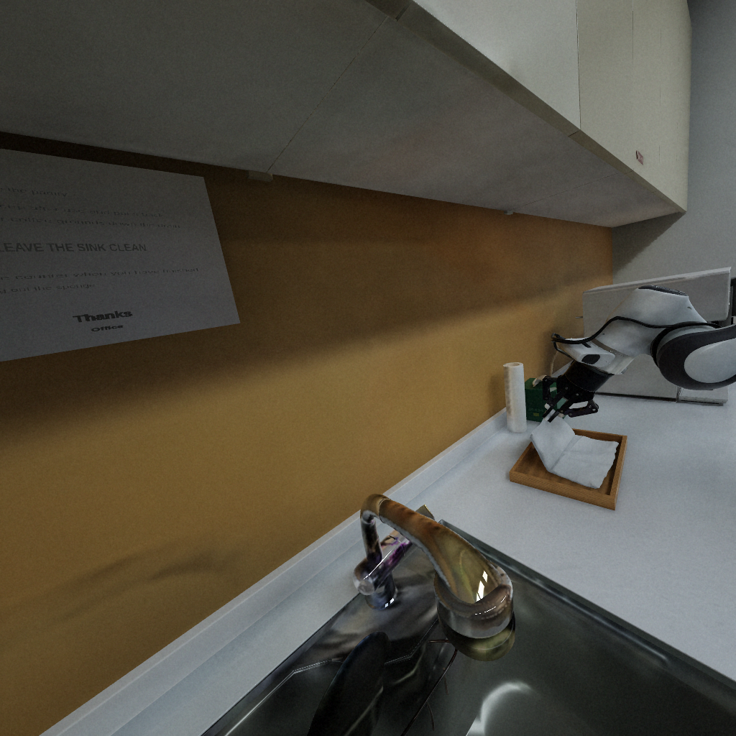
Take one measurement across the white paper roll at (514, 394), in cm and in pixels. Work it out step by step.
Physical size ≈ 22.3 cm
Edges: (513, 362), (517, 433)
Apparent size = √((517 − 513)² + (433 − 362)²) = 71 px
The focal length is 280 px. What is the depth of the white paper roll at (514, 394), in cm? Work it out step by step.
Distance from the camera = focal length × physical size ÷ apparent size = 280 × 22.3 ÷ 71 = 87.9 cm
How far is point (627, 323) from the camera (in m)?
0.55
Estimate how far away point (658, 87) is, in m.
0.87
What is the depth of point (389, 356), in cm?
64.0
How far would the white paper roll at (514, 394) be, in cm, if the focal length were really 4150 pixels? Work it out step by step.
Distance from the camera = focal length × physical size ÷ apparent size = 4150 × 22.3 ÷ 71 = 1303.5 cm
